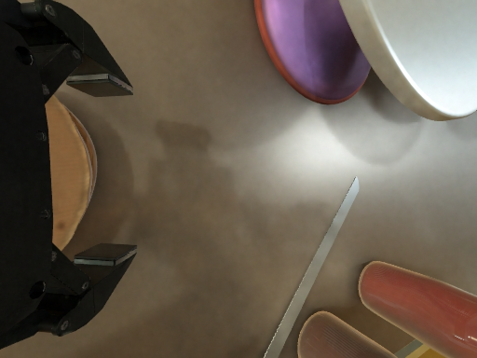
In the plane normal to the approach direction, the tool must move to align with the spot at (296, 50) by 13.6 centimeters right and 13.8 centimeters up.
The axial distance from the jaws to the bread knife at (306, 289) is 13.7 centimeters.
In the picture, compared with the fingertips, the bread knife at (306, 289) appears lower.
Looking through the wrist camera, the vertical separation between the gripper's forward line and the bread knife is 16.1 centimeters down.
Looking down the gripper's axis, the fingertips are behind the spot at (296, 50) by 10.9 centimeters.
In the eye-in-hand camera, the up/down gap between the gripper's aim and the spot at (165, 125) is 4.3 centimeters up.
